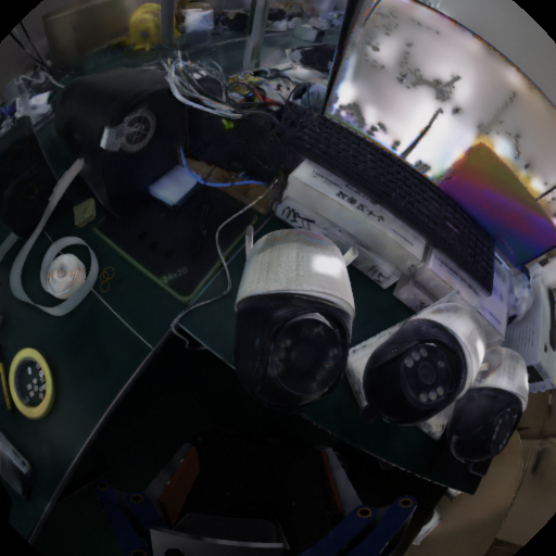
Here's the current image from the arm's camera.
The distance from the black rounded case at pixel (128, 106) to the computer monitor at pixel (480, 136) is 53.1 cm.
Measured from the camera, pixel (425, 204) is 36.4 cm away.
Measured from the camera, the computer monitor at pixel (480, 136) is 26.3 cm away.
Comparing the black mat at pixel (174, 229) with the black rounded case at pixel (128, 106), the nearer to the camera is the black rounded case.
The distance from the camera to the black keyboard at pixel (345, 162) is 36.6 cm.
